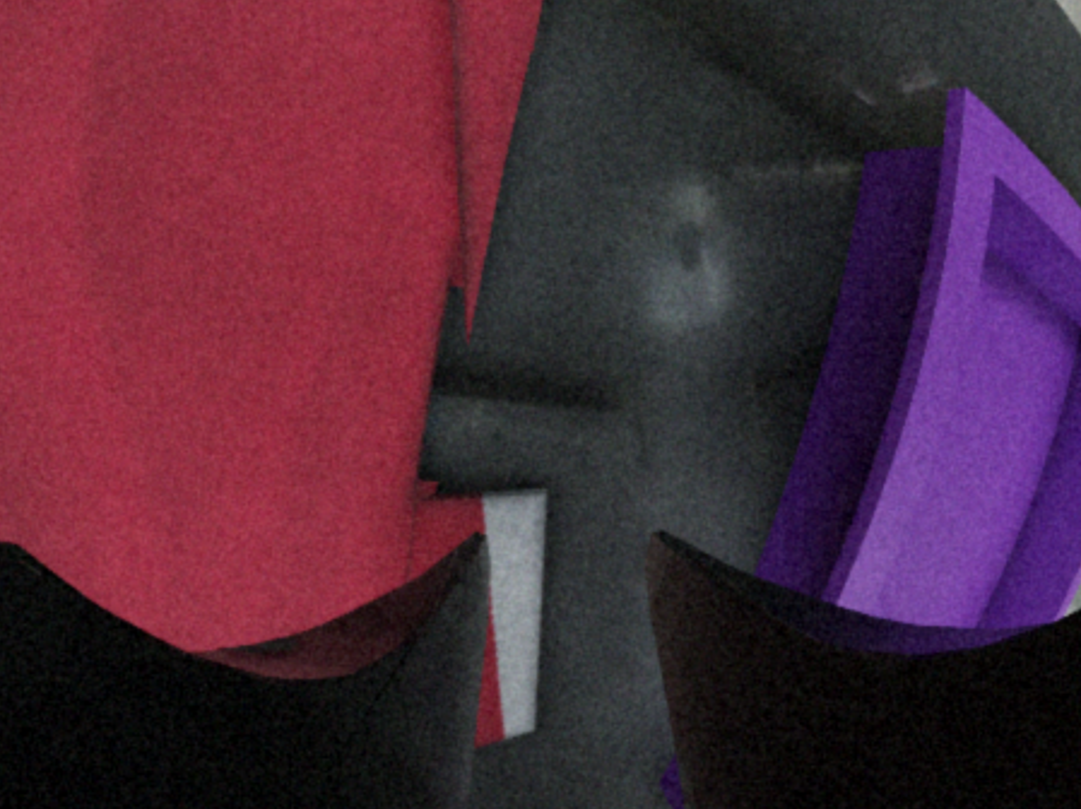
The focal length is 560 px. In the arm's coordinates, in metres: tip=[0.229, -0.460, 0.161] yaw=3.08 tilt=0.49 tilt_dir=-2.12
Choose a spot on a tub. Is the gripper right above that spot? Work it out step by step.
Tub: pixel (985, 386)
Spot straight below the gripper: (507, 429)
Offset right in the picture ≈ 0.253 m
Offset up in the picture ≈ 0.010 m
Picture right, in the arm's axes = (cos(yaw), sin(yaw)) = (cos(3.08), sin(3.08)) = (-0.998, 0.062)
Picture up, in the arm's axes = (-sin(yaw), cos(yaw)) = (-0.062, -0.998)
Move = offset right × picture right + offset up × picture up = 0.253 × (-0.998, 0.062) + 0.010 × (-0.062, -0.998) = (-0.253, 0.006) m
Target = tip + move = (0.229, -0.460) + (-0.253, 0.006) = (-0.024, -0.454) m
Length of the move = √((-0.253)² + 0.006²) = 0.253 m
Lined up (within 0.02 m)? 0.253 ≥ 0.02, so no
